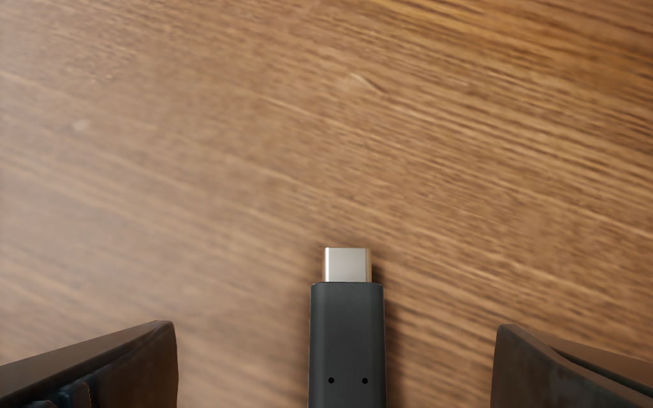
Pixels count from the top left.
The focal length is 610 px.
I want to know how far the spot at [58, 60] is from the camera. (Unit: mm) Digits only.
125

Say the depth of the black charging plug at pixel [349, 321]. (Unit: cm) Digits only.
9.4

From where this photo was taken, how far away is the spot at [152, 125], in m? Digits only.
0.118

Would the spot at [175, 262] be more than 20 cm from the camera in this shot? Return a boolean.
false

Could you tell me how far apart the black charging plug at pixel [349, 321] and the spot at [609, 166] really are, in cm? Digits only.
6.0

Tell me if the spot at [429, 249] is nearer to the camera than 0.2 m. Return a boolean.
true

